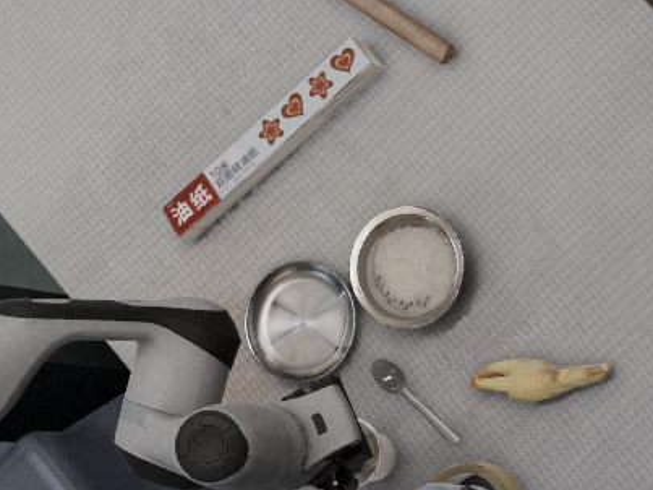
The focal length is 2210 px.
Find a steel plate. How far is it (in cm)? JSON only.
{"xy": [292, 325], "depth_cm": 256.0}
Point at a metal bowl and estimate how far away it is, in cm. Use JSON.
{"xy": [371, 234], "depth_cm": 250.4}
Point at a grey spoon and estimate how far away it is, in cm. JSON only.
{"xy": [391, 383], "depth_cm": 249.7}
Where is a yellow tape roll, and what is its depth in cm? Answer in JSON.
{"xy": [462, 469], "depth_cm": 239.4}
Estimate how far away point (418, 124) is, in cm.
254.1
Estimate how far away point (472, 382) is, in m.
2.43
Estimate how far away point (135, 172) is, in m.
2.68
